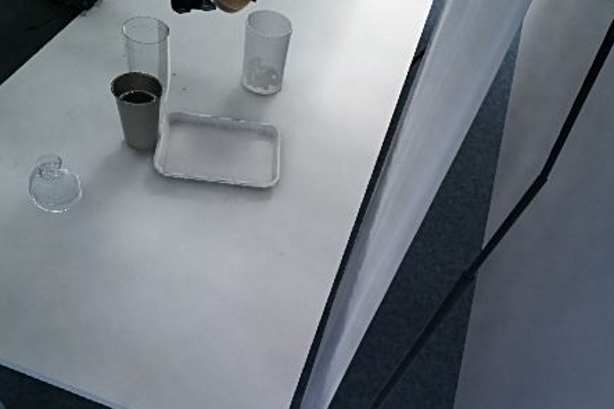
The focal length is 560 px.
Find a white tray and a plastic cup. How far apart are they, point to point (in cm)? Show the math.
White tray: at (259, 151), depth ≈ 114.0 cm
Plastic cup: at (262, 47), depth ≈ 115.5 cm
Difference across the image ≈ 21.6 cm
Depth difference = 115.5 − 114.0 = 1.5 cm
Straight-line distance = √(difference across the image² + depth difference²) = √(21.6² + 1.5²) = 21.7 cm
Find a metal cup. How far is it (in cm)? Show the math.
Position in the image: (135, 111)
Opposite edges: (137, 72), (137, 150)
Apparent size = 150 − 72 = 78 px
True size ≈ 14.1 cm
Distance from the camera = focal length × true size / apparent size = 560 × 14.1 / 78 = 101.2 cm
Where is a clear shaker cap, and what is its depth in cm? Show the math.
Position in the image: (45, 186)
Opposite edges: (35, 203), (71, 167)
Apparent size = √((71 − 35)² + (203 − 167)²) = 51 px
True size ≈ 8.7 cm
Distance from the camera = focal length × true size / apparent size = 560 × 8.7 / 51 = 95.5 cm
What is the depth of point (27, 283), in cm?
88.8
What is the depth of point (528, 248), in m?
1.570
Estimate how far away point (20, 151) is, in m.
1.038
